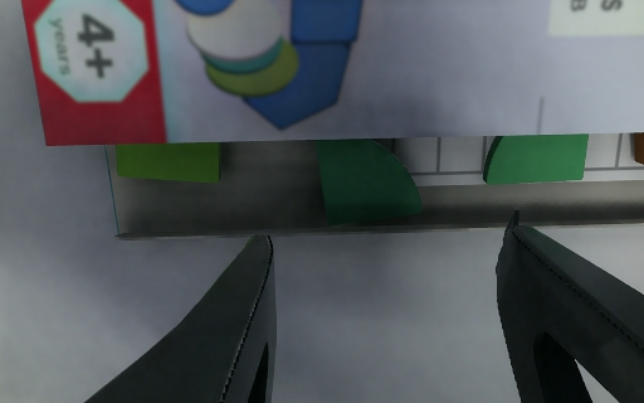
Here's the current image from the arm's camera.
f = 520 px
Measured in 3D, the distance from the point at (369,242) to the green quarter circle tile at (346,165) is 1.1 in.
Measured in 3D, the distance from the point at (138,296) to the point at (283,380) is 2.0 in.
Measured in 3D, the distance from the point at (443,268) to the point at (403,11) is 3.1 in.
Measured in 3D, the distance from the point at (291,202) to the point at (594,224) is 3.1 in.
